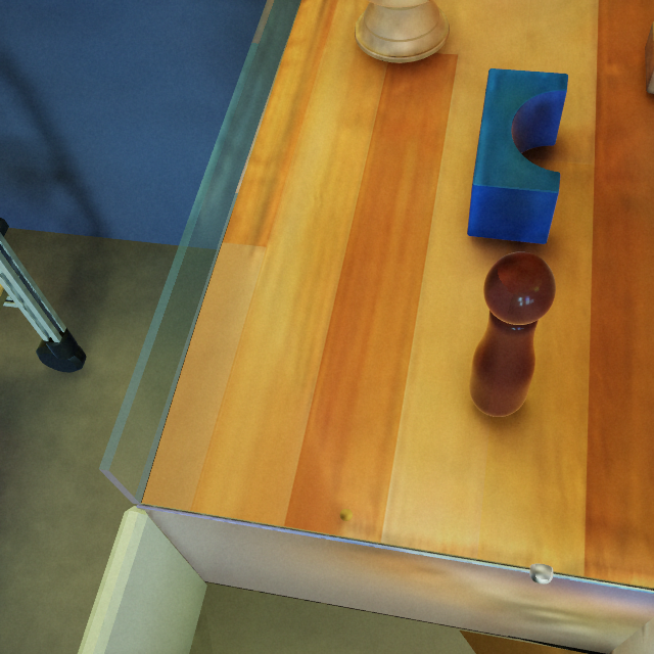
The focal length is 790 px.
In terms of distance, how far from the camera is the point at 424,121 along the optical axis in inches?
13.06

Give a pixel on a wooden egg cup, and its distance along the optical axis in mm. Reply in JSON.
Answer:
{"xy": [416, 18], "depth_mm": 342}

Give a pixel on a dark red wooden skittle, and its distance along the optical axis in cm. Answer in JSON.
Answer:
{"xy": [497, 376], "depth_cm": 23.3}

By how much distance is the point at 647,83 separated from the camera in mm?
327

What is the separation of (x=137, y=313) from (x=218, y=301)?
27.07 inches

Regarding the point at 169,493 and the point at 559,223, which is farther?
the point at 559,223

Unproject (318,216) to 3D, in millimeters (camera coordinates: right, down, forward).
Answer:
(-3, -44, 309)

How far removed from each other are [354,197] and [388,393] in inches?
3.47

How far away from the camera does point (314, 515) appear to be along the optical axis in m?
0.246

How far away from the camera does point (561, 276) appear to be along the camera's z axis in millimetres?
285

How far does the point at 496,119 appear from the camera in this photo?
0.288m

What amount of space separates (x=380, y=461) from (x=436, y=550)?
33 mm

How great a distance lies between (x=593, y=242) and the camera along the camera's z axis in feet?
0.956

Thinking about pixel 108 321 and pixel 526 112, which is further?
pixel 108 321

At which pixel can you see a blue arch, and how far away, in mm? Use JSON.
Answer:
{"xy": [526, 215], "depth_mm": 280}

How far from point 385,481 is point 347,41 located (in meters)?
0.213

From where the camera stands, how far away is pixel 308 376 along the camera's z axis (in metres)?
0.272

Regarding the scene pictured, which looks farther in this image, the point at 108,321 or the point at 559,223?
the point at 108,321

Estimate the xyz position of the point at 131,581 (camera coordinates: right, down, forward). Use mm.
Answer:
(-61, 80, 246)

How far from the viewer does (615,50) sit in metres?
0.344
